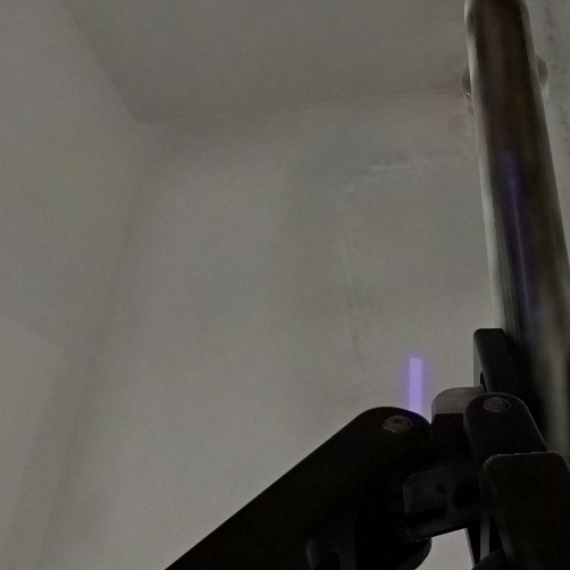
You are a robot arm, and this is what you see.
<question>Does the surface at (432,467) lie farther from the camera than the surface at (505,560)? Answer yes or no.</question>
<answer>Yes.</answer>
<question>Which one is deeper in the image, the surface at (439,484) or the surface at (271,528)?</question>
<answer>The surface at (439,484).</answer>
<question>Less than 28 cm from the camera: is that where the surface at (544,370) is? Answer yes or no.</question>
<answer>Yes.</answer>
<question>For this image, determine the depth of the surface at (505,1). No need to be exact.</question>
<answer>20 cm.</answer>
